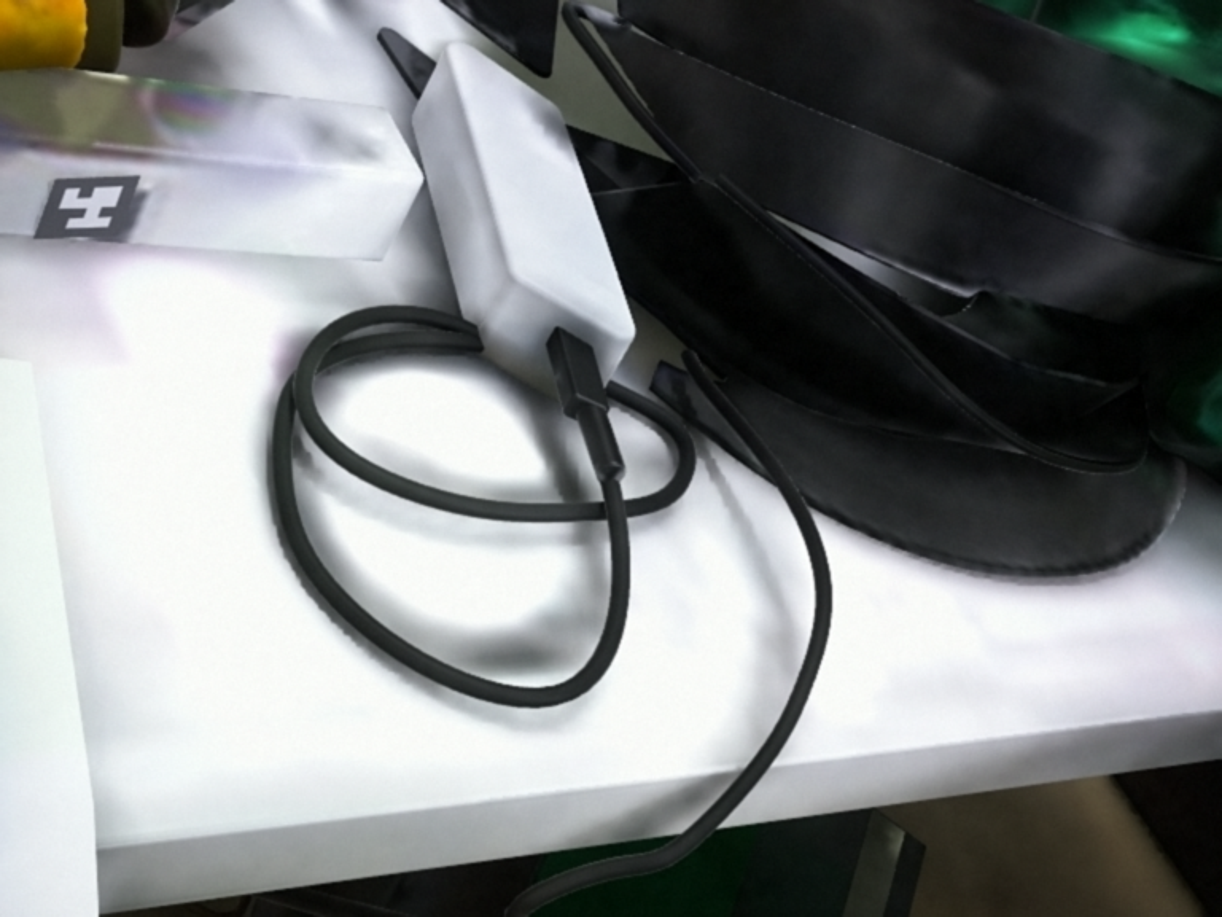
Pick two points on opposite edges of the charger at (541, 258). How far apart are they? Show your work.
Physical size ≈ 3.9 cm
Edges: (455, 289), (604, 237)
Size in pixels = √((604 - 455)² + (289 - 237)²) = 158 px
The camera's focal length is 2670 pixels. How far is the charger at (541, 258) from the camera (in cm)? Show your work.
Depth = focal length × physical size / size in pixels = 2670 × 3.9 / 158 = 65.9 cm
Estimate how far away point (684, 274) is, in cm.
67.4
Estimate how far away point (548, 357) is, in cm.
63.5
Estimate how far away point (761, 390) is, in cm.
67.9
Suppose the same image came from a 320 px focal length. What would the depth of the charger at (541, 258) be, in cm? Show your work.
Depth = focal length × physical size / size in pixels = 320 × 3.9 / 158 = 7.9 cm
